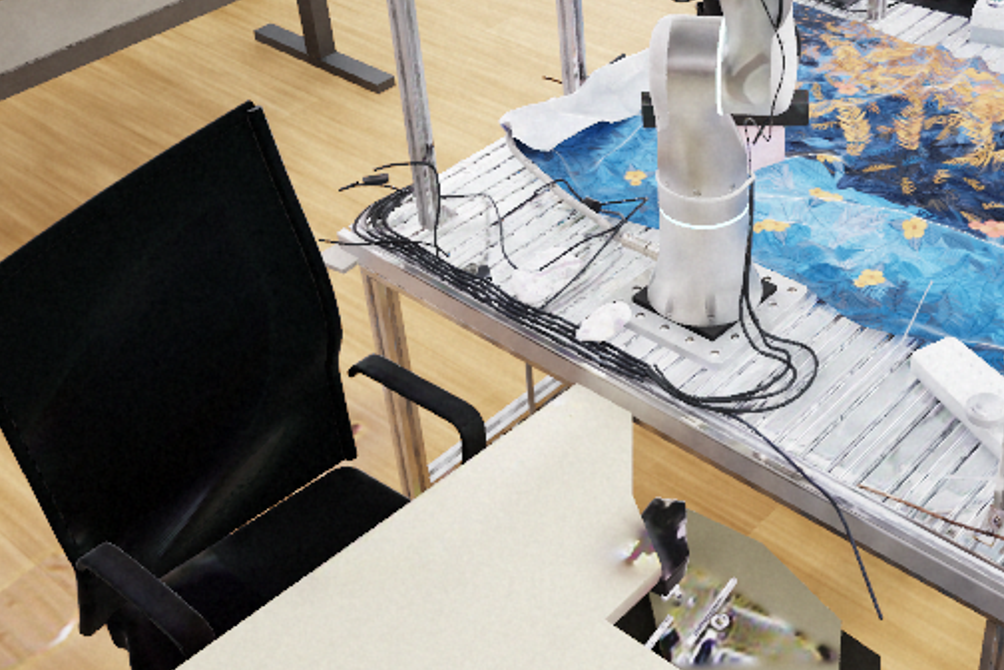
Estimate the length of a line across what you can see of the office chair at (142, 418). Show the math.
Real size ≈ 46.5 cm
Opposite edges: (22, 472), (342, 331)
Size in pixels = √((342 - 22)² + (472 - 331)²) = 350 px
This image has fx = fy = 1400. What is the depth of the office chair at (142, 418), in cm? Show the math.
Distance from the camera = focal length × real size / size in pixels = 1400 × 46.5 / 350 = 186.0 cm
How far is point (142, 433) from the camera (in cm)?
184.5
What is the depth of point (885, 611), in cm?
249.8
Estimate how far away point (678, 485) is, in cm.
277.1
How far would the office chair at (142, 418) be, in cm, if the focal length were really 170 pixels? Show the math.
Distance from the camera = focal length × real size / size in pixels = 170 × 46.5 / 350 = 22.6 cm
